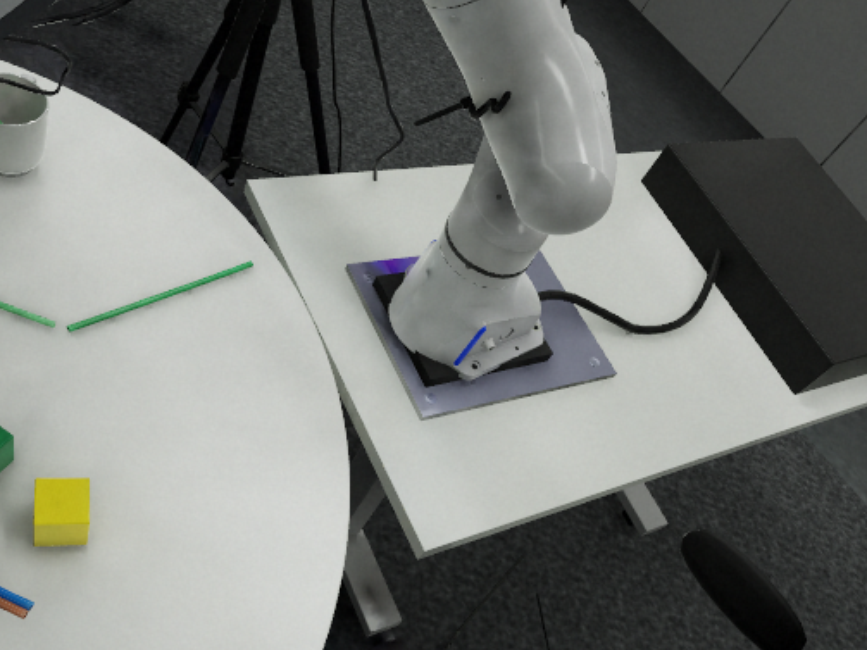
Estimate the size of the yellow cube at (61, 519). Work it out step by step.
Actual size ≈ 6.6 cm
Edge pixels: (61, 477), (61, 544)
Apparent size = 544 - 477 = 67 px
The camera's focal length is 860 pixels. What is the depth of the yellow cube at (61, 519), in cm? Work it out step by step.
Distance from the camera = focal length × actual size / apparent size = 860 × 6.6 / 67 = 84.7 cm
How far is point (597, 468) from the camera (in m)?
1.131
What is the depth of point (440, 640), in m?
1.723
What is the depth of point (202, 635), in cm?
83.7
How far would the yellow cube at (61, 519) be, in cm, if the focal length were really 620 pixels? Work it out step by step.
Distance from the camera = focal length × actual size / apparent size = 620 × 6.6 / 67 = 61.1 cm
